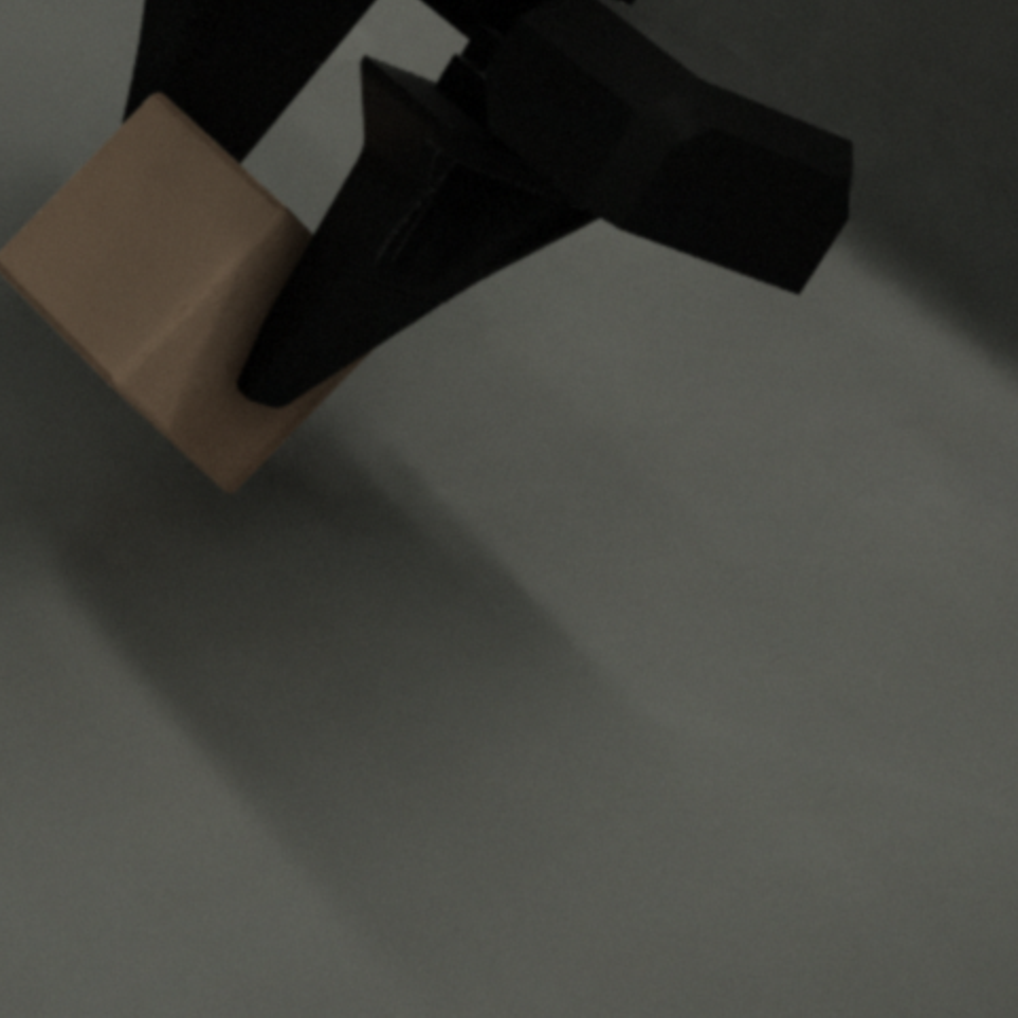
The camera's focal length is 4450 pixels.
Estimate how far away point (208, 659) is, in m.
0.814
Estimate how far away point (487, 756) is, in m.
0.790
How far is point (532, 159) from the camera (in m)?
0.743
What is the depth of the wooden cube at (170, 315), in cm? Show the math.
Actual span ≈ 4.5 cm
Opposite edges: (105, 383), (281, 203)
Span in pixels = √((281 - 105)² + (383 - 203)²) = 252 px
Distance from the camera = focal length · actual span / span in pixels = 4450 · 4.5 / 252 = 79.5 cm
